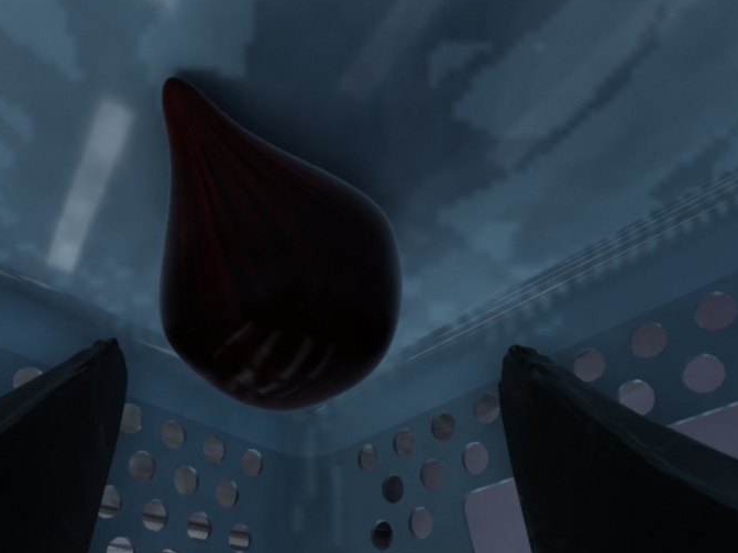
The 3D distance between pixel (106,476) and the small dark red fruit at (295,256) comes to 3 inches.
distance from pixel (281,258) to pixel (371,395) is roughly 4 inches
Of the two, pixel (371,395) and pixel (281,258), the farther is pixel (371,395).
In camera coordinates, the small dark red fruit at (295,256) has a depth of 4 inches.
Between pixel (724,170) and pixel (538,466), the one that comes first in depth is pixel (538,466).
Measured from the camera, pixel (256,120) is 5 inches away.
Pixel (707,461) appears at a camera distance of 4 inches.
